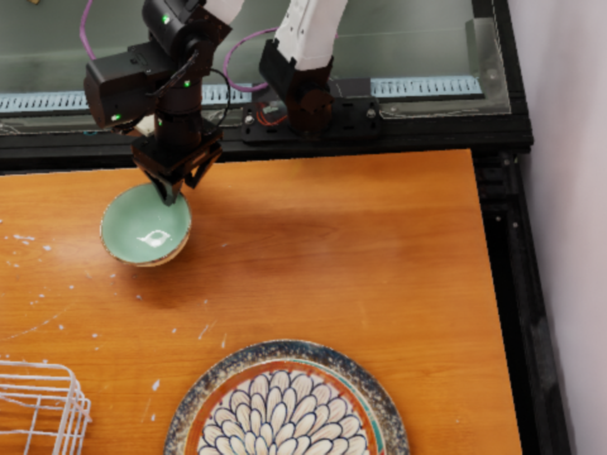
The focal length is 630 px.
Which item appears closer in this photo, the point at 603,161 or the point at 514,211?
the point at 603,161

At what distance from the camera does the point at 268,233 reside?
0.854 m

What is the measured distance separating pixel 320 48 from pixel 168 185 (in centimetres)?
24.8

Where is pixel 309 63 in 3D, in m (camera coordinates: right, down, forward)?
(0.007, -0.201, 0.774)

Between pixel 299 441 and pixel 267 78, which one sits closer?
pixel 299 441

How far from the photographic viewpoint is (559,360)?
80.3 cm

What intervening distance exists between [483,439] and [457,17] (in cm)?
65.0

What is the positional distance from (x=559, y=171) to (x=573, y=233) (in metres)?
0.088

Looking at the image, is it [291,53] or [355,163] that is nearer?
[291,53]

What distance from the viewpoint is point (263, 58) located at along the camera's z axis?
31.99 inches

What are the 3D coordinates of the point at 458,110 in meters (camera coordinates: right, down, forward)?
(0.224, -0.169, 0.920)

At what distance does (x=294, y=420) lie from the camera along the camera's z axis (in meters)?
0.702

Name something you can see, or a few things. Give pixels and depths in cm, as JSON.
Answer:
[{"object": "light green bowl", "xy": [143, 212], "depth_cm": 85.5}, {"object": "white wire dish rack", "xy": [70, 401], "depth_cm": 65.0}]

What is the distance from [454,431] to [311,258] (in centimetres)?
27.3

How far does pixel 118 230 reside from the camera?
833 millimetres

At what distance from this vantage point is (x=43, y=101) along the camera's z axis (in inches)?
39.18

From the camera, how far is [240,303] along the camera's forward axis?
0.809 meters

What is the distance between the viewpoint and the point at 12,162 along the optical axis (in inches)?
38.02
